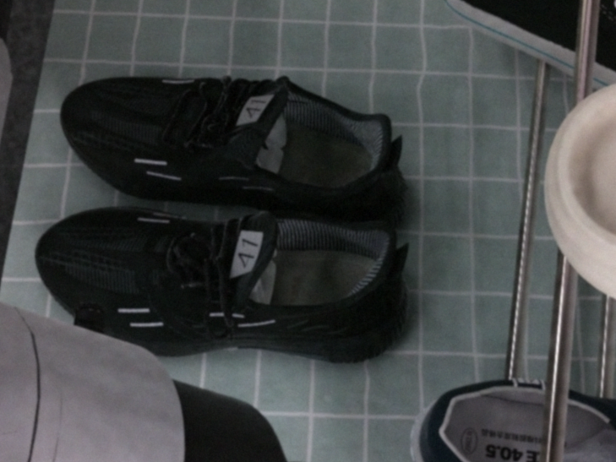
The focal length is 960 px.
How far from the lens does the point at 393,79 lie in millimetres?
781

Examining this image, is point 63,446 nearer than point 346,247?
Yes

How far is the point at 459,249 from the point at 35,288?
31.9 cm

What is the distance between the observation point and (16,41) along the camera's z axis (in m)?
1.677

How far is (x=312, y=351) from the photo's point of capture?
2.233 ft

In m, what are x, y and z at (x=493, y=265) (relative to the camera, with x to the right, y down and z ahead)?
(0.142, 0.026, 0.723)

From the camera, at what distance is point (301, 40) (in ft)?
2.618

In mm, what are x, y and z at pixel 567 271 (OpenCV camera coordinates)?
(135, 21, 490)

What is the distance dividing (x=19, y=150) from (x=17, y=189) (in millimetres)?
70

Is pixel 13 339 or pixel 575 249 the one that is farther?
pixel 575 249

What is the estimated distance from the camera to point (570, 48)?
2.214 feet

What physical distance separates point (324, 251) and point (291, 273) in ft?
0.094

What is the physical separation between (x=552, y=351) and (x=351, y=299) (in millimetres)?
176

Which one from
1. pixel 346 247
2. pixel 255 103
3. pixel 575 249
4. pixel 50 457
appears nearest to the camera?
pixel 50 457

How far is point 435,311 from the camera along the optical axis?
71.0 cm

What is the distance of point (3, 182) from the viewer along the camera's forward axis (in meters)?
1.577

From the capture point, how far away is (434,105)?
0.775m
